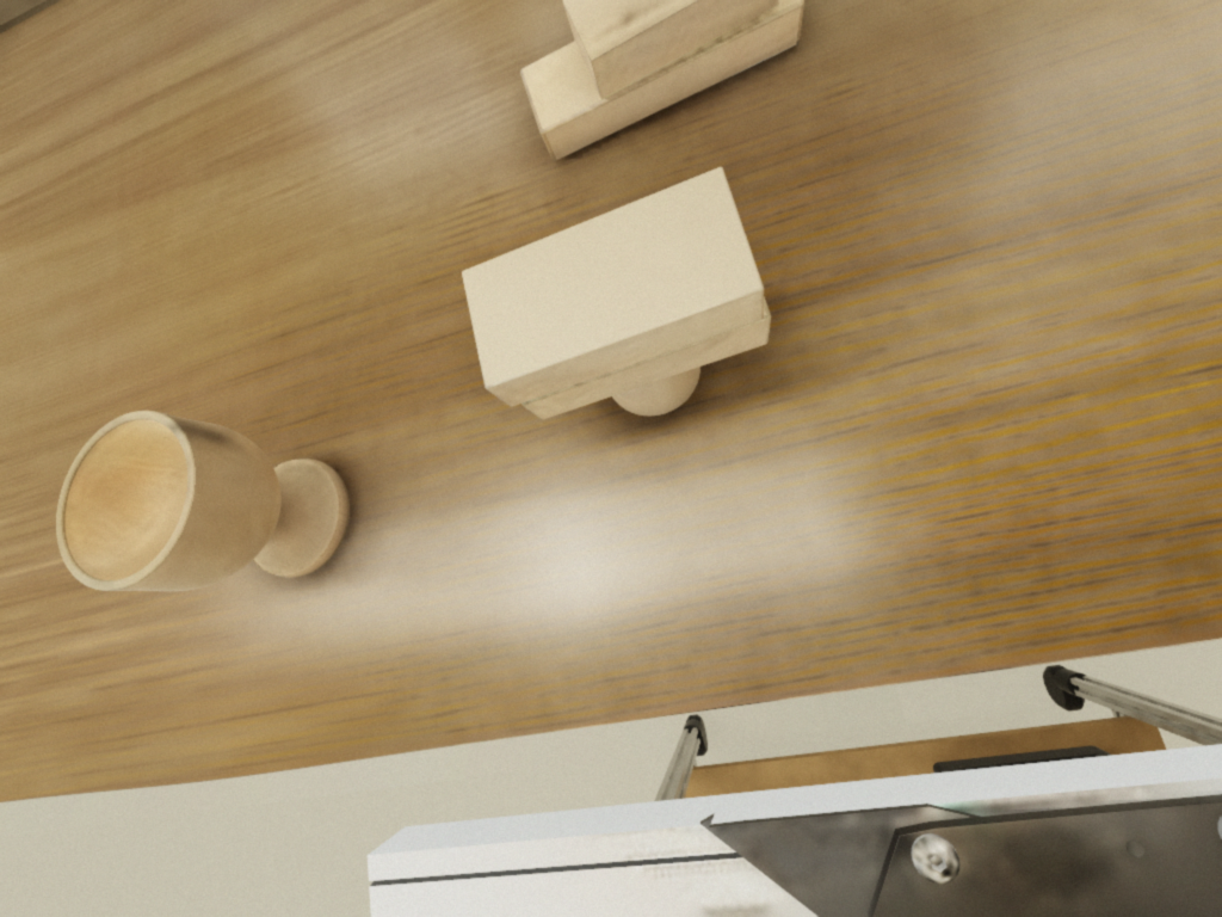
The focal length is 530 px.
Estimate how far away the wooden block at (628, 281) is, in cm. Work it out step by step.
Real size ≈ 6.0 cm
Edges: (475, 336), (748, 240)
Size in the image = √((748 - 475)² + (336 - 240)²) = 289 px
Depth = focal length × real size / size in the image = 530 × 6.0 / 289 = 11.0 cm
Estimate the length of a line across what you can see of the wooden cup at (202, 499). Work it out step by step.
Real size ≈ 4.5 cm
Edges: (202, 421), (202, 587)
Size in the image = 587 - 421 = 166 px
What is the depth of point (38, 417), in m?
0.235
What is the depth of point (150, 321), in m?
0.229
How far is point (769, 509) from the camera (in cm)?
15.0
